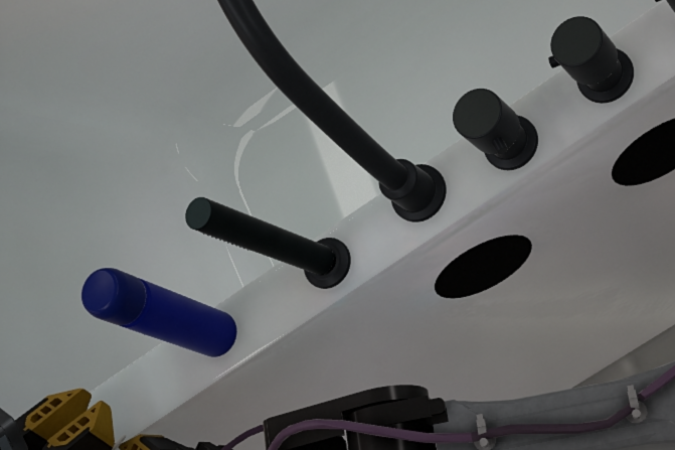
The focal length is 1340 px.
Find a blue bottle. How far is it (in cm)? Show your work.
Location: (181, 328)
Endpoints: (172, 344), (190, 298)
Span in the image = sqrt((190 - 172)^2 + (344 - 298)^2) = 49 px
Actual span ≈ 4.4 cm
Distance from the camera = focal length * actual span / span in the image = 1340 * 4.4 / 49 = 120.3 cm
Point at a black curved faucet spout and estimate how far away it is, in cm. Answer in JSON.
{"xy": [415, 192], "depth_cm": 116.9}
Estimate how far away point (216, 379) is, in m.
1.249
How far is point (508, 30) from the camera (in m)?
1.789
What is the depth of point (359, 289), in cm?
121.5
